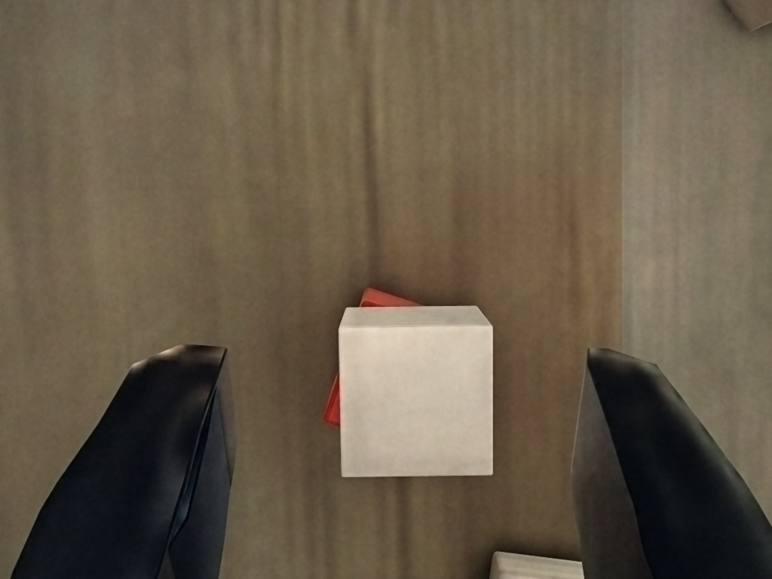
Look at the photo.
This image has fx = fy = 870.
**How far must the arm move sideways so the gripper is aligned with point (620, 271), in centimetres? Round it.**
6 right

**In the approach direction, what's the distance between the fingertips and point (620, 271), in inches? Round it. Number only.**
3

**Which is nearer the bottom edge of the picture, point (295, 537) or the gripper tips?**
point (295, 537)

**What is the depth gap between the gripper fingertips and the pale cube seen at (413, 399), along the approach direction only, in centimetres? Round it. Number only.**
2

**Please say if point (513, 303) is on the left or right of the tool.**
right

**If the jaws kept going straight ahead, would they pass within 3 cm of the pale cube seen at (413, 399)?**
yes

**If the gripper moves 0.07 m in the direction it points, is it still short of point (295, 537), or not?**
no

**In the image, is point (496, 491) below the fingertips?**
yes

